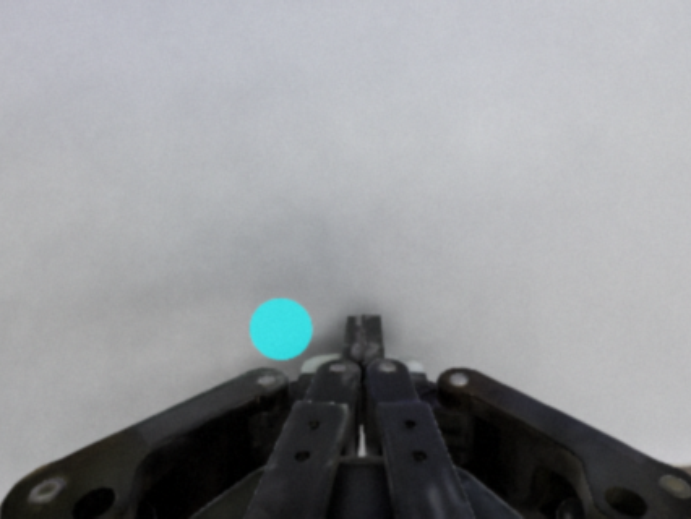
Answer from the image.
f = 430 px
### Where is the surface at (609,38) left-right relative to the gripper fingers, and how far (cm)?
8.9 centimeters to the right.

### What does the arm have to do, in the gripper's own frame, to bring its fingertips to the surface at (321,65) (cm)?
1.5 centimeters to the left; 9.9 centimeters up; 2.0 centimeters forward.

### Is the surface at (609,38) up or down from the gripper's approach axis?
Up.

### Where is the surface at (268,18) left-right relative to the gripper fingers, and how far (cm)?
3.4 centimeters to the left.

